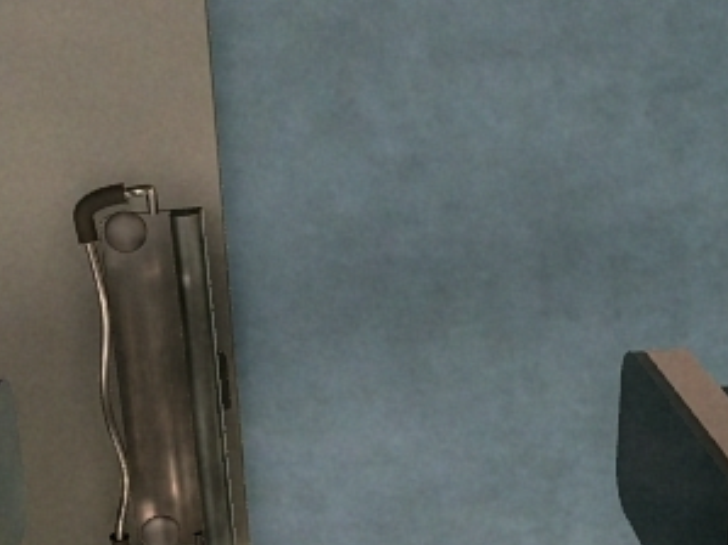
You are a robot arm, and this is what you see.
> distance camera the point at (64, 98)
~26.7 cm.
> Based on this photo, what's the distance between the point at (573, 310) and the point at (532, 1)?
~7.5 cm.
> How far away from the viewer does the point at (422, 492) sit?
~30.5 cm.
> Does the point at (337, 524) lie beyond 20 cm of the camera?
Yes.
> Tell me how far into the scene the point at (329, 200) sits, measured from the camera.
~28.4 cm.
> how far the point at (329, 200) from the point at (71, 514)
~10.2 cm.
> Measure the point at (64, 98) to the point at (422, 492), straight line.
~13.3 cm.
> distance from camera to the point at (71, 514)?
~29.2 cm.
